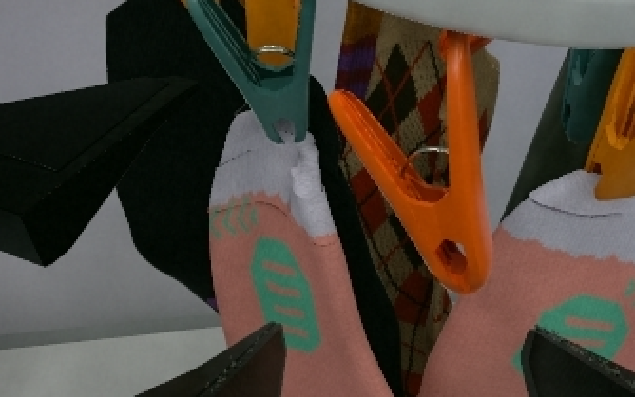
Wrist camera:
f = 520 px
**Question:** What is the depth value of the white clip hanger located at (272,76) (meters)?
**Answer:** 0.169

**Question:** Next, the distance between the white clip hanger located at (272,76) and point (506,392). Give it in meters.
**Answer:** 0.157

**Question:** How far back from the lens is point (211,33) (meters)?
**Answer:** 0.144

**Question:** What is the distance between the camera and point (622,213) (meters)?
**Answer:** 0.162

**Question:** Between point (601,264) and point (194,76), which is nearer the lens?
**Answer:** point (601,264)

